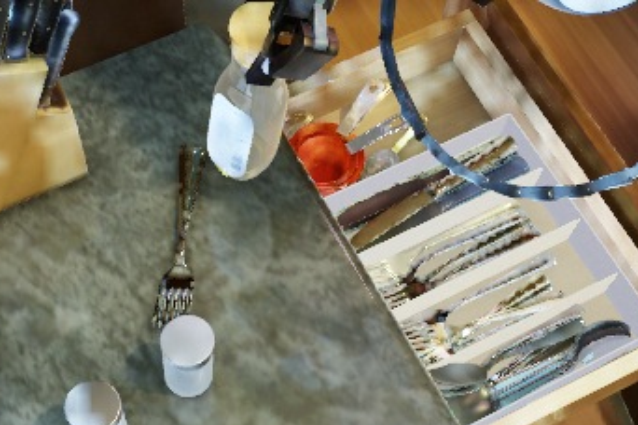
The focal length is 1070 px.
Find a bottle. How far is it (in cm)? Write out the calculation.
Pixel: (239, 155)
Endpoints: (211, 110), (283, 126)
Size in pixels = sqrt((283 - 211)**2 + (126 - 110)**2) = 74 px
Real size ~ 6.2 cm
Distance from the camera = focal length * real size / size in pixels = 1070 * 6.2 / 74 = 89.6 cm
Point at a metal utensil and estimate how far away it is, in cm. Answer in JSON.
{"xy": [527, 271], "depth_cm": 114.4}
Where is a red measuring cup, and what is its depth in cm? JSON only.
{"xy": [331, 168], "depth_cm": 118.8}
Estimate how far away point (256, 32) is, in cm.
79.7
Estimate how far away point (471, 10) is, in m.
1.24
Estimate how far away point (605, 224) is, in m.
1.10
